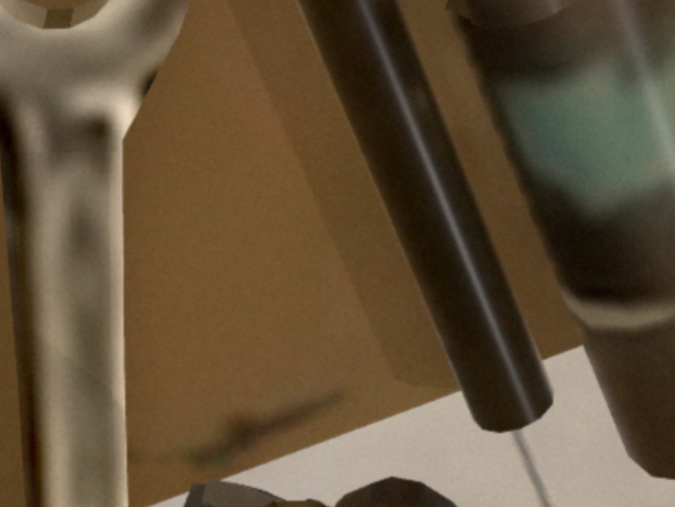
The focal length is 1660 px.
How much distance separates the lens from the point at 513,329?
170mm

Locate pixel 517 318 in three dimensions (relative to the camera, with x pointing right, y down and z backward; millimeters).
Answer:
(18, 7, -170)

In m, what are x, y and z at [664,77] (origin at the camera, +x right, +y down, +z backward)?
(0.029, -0.016, -0.149)

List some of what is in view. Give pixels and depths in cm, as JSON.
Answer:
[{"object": "small silver wrench", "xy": [95, 73], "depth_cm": 15.4}]

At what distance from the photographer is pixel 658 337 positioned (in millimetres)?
160

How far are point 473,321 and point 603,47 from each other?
3.4 cm

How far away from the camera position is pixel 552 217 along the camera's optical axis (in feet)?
0.52

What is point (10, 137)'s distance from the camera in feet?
0.51

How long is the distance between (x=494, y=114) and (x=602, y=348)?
0.085ft

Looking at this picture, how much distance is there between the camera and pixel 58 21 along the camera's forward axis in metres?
0.15

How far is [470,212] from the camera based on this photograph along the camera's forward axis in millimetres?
164

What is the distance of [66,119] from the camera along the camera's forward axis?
15.6 cm

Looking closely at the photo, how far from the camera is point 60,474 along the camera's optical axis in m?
0.18
